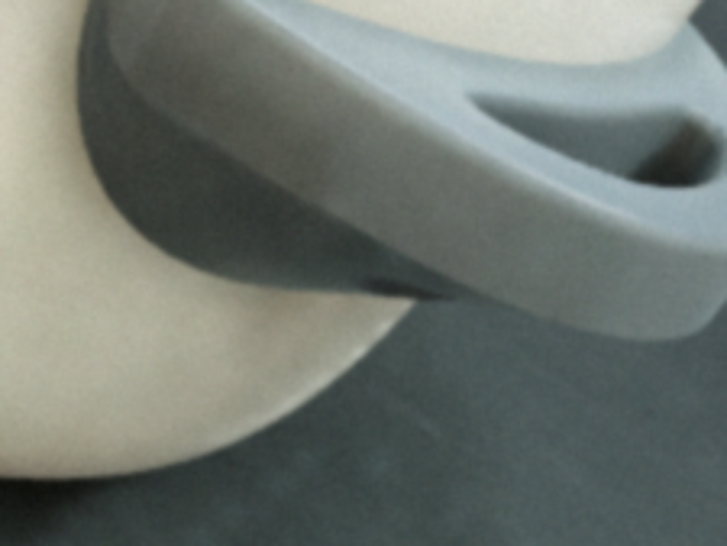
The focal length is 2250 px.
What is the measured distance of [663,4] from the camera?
6.09 inches

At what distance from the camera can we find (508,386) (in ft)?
0.76

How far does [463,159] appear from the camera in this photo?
129mm

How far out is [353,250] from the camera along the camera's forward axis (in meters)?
0.14

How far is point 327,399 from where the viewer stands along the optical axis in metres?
0.21

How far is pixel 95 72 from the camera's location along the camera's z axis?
13.2 cm

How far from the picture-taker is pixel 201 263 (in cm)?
14.4

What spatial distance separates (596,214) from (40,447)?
0.05m

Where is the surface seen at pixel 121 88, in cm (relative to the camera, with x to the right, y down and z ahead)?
(-1.4, -1.1, 13.1)

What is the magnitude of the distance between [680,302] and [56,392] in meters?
0.04

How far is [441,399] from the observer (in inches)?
8.67

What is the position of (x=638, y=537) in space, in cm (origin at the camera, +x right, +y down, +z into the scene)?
(2.6, 2.6, 22.0)

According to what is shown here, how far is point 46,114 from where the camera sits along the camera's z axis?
0.14 metres

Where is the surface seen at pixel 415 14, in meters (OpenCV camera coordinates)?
(0.003, -0.015, 0.136)
